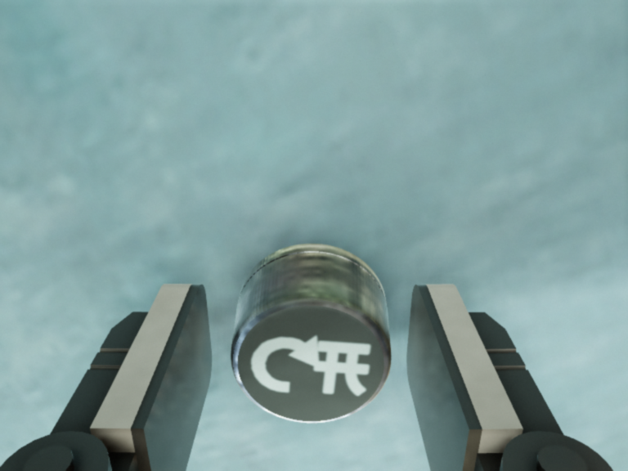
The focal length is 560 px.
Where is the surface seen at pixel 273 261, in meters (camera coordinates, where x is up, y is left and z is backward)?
(-0.005, 0.008, -0.107)

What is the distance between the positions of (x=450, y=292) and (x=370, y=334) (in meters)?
0.015

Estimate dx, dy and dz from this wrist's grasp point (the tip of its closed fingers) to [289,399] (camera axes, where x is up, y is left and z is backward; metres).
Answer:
(-0.011, 0.004, -0.002)

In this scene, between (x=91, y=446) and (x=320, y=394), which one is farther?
(x=320, y=394)

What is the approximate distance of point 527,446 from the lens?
64mm

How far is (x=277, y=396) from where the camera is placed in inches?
4.05

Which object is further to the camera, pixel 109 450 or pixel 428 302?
pixel 428 302

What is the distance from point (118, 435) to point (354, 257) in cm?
5.6

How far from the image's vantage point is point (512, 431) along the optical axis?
0.223ft

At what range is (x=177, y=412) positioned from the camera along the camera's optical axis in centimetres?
8.3

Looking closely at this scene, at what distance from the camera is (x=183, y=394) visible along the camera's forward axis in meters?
0.087

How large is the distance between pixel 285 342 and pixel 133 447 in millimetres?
34

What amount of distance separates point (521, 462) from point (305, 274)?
0.159ft

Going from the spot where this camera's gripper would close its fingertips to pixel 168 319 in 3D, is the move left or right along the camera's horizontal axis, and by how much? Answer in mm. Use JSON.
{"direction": "left", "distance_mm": 22}

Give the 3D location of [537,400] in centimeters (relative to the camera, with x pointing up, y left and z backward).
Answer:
(-2.3, -3.1, -7.8)

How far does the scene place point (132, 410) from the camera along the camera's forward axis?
7.1 cm

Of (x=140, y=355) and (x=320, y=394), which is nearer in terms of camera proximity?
(x=140, y=355)

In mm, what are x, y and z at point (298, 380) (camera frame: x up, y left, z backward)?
(-26, 3, -101)

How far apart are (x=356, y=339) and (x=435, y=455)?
0.073 feet

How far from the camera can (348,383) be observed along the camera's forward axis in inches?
3.99

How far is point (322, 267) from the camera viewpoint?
102 mm

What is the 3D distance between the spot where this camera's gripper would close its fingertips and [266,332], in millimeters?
9

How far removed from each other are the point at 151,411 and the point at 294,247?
1.81 inches

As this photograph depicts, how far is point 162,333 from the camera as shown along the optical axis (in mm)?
85
